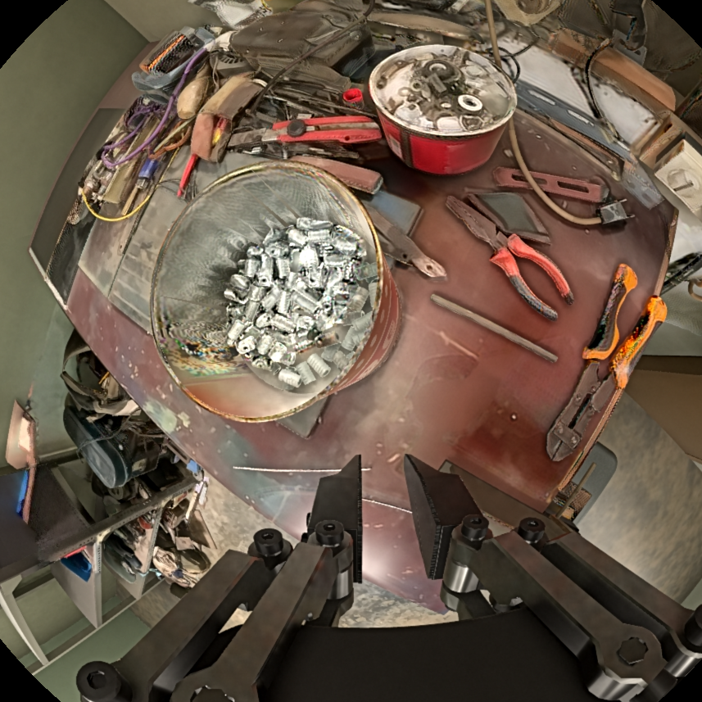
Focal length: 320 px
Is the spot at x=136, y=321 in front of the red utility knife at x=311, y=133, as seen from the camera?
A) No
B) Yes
A) No
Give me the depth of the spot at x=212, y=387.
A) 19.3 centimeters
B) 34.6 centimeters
A) 19.3 centimeters
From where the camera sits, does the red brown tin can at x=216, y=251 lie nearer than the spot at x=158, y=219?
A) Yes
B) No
A) Yes
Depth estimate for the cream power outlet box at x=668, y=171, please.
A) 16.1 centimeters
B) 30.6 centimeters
A) 16.1 centimeters
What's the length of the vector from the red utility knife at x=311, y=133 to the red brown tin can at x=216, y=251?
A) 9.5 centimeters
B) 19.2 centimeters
B) 19.2 centimeters
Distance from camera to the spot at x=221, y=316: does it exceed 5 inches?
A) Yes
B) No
A) Yes
